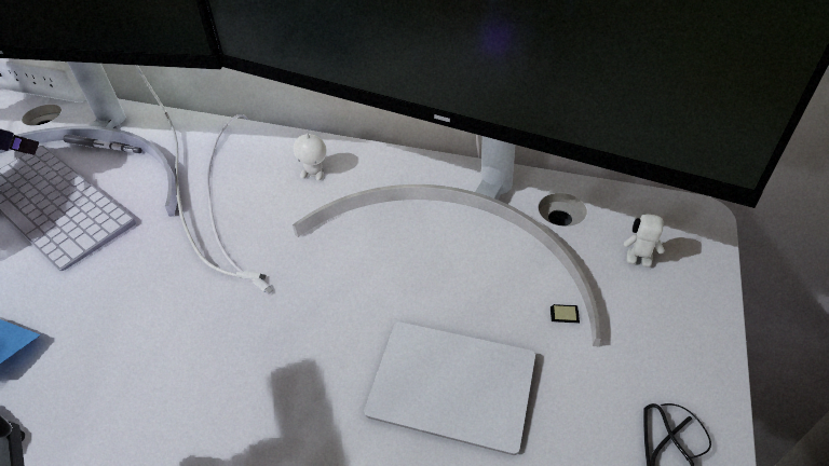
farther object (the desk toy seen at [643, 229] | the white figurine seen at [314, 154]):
the white figurine
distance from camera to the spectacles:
22.5 inches
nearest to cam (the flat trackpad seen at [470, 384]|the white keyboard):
the flat trackpad
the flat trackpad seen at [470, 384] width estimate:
6.3 inches
